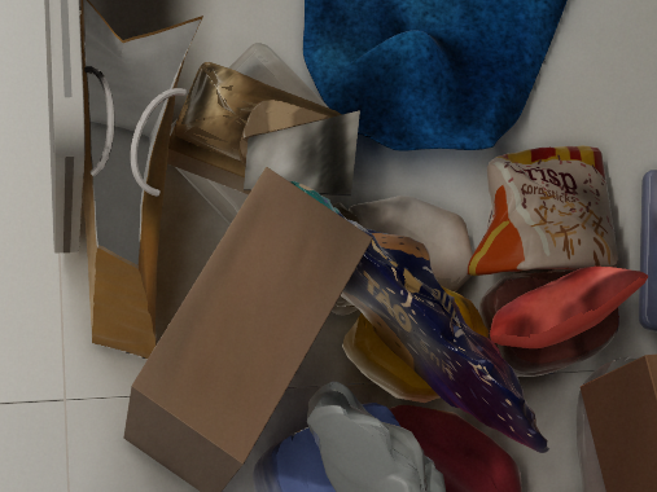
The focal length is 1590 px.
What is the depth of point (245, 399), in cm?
104.1
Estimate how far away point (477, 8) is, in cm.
140.5
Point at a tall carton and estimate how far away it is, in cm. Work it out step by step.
Pixel: (180, 386)
Edges: (184, 299), (297, 368)
Apparent size = √((297 - 184)² + (368 - 299)²) = 132 px
Physical size ≈ 8.8 cm
Distance from the camera = focal length × physical size / apparent size = 1590 × 8.8 / 132 = 106.0 cm
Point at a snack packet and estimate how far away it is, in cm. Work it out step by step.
Pixel: (568, 200)
Edges: (488, 212), (610, 204)
Apparent size = √((610 - 488)² + (212 - 204)²) = 122 px
Physical size ≈ 9.9 cm
Distance from the camera = focal length × physical size / apparent size = 1590 × 9.9 / 122 = 129.0 cm
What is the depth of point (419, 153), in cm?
137.2
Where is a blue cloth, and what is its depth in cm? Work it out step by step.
Pixel: (380, 17)
Edges: (307, 67), (555, 30)
Apparent size = √((555 - 307)² + (67 - 30)²) = 251 px
Physical size ≈ 22.5 cm
Distance from the camera = focal length × physical size / apparent size = 1590 × 22.5 / 251 = 142.5 cm
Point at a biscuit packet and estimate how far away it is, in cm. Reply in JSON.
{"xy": [384, 279], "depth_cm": 113.0}
